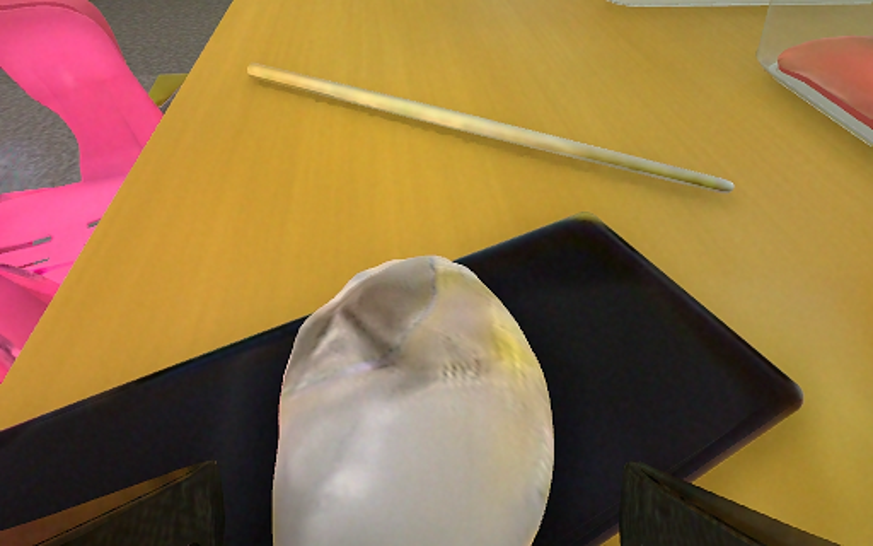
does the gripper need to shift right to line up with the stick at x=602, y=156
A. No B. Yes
B
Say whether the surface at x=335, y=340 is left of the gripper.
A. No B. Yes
B
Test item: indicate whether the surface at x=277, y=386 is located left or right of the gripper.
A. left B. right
A
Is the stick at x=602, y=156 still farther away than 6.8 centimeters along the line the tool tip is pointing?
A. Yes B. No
A
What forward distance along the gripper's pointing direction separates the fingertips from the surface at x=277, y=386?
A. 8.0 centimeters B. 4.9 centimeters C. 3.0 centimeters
C
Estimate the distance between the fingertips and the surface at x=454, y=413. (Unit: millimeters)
15 millimeters
